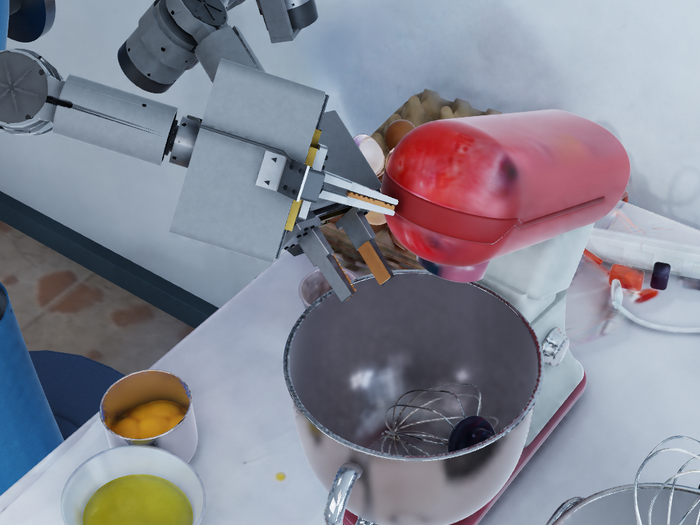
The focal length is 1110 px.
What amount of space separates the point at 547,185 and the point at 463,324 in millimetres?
214

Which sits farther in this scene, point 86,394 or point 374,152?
point 86,394

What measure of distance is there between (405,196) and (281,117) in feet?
0.384

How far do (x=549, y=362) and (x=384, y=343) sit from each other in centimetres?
16.4

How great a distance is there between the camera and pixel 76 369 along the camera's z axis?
6.354ft

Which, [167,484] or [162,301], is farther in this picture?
[162,301]

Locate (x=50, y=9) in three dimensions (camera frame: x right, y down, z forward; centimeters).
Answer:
(-34.3, -29.0, 127.2)

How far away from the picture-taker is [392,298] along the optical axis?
3.515 feet

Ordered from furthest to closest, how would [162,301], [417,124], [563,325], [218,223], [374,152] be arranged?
[162,301] > [417,124] > [374,152] > [563,325] > [218,223]

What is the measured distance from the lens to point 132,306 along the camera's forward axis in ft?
7.933

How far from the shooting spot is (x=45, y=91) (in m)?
0.828

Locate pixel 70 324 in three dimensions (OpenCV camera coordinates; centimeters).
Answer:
(-60.0, 13.3, 238.3)

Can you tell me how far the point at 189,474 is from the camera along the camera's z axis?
1.066 meters

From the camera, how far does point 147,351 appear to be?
231.7cm

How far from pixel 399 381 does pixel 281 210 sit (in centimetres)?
33.7

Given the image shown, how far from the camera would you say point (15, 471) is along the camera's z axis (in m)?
1.639

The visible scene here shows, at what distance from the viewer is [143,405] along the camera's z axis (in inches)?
46.25

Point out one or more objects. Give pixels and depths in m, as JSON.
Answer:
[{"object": "egg yolk container", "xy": [126, 414], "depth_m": 1.166}]
